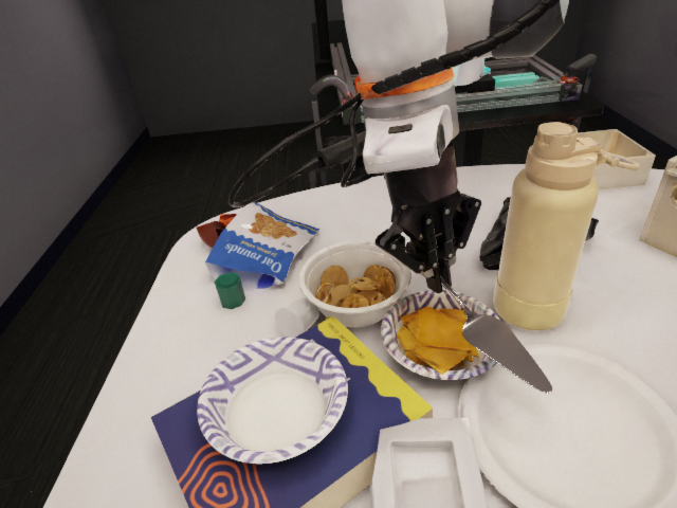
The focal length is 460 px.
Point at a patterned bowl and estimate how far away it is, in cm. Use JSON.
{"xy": [264, 423], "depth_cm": 47.8}
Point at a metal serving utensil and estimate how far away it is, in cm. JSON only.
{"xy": [512, 358], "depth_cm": 47.6}
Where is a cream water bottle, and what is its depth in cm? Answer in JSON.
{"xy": [530, 277], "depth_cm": 56.0}
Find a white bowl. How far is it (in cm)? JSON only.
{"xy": [366, 256], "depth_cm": 70.0}
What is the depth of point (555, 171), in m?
0.486
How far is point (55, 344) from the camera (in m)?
1.741
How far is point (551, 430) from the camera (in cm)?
49.4
